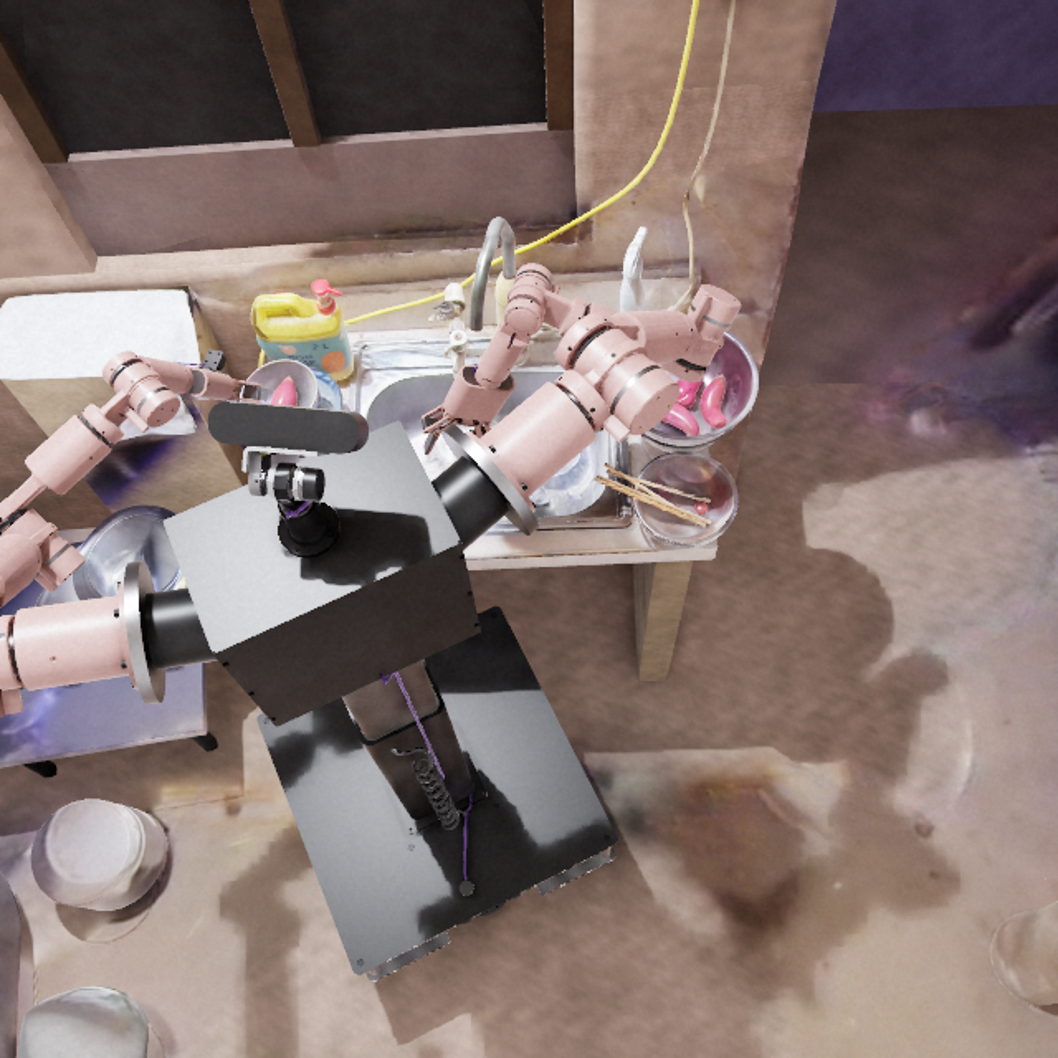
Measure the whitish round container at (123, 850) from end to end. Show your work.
True span ≈ 27.7 cm
Endpoints: (33, 843), (161, 866)
Span in pixels = √((161 − 33)² + (866 − 843)²) = 130 px
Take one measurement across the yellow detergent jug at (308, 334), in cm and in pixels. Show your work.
True span ≈ 18.3 cm
Endpoints: (251, 321), (350, 345)
Span in pixels = √((350 − 251)² + (345 − 321)²) = 102 px
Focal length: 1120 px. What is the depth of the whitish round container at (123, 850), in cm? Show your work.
Depth = focal length × true span / span in pixels = 1120 × 27.7 / 130 = 238.6 cm
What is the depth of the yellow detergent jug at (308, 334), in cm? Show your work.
Depth = focal length × true span / span in pixels = 1120 × 18.3 / 102 = 200.9 cm
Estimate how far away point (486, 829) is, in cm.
223.0
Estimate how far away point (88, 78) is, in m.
1.70
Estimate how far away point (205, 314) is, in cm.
215.0
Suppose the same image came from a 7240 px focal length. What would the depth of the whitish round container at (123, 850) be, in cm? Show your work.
Depth = focal length × true span / span in pixels = 7240 × 27.7 / 130 = 1542.7 cm
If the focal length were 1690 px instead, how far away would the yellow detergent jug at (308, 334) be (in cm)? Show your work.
Depth = focal length × true span / span in pixels = 1690 × 18.3 / 102 = 303.2 cm
